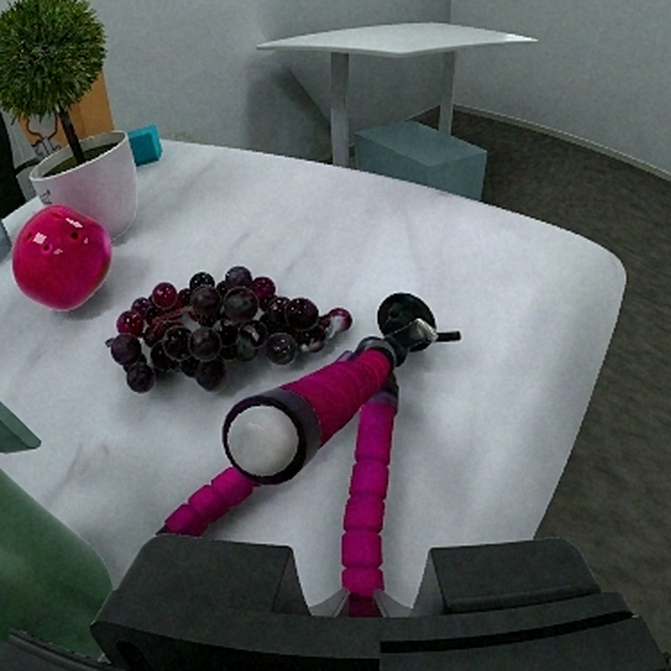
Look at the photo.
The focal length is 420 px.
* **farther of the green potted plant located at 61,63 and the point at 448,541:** The green potted plant located at 61,63
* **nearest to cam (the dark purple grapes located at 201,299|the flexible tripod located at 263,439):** The flexible tripod
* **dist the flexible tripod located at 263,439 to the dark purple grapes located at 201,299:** 171 millimetres
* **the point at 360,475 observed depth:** 161 millimetres
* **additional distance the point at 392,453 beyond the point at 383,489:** 33 millimetres
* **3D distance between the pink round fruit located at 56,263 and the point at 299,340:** 175 millimetres
